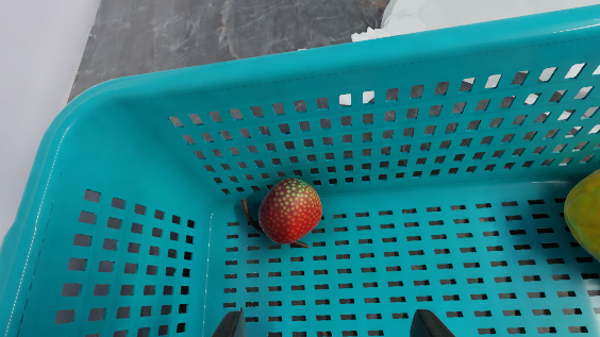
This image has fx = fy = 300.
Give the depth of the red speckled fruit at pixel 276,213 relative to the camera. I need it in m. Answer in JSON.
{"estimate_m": 0.174}

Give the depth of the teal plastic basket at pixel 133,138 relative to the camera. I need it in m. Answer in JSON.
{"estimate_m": 0.159}

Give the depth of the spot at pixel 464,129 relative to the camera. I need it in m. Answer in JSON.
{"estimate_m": 0.157}

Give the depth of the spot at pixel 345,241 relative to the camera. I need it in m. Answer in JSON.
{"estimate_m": 0.202}

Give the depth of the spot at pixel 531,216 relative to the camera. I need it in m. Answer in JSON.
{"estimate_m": 0.187}

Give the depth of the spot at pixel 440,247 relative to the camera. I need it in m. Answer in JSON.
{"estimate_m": 0.188}

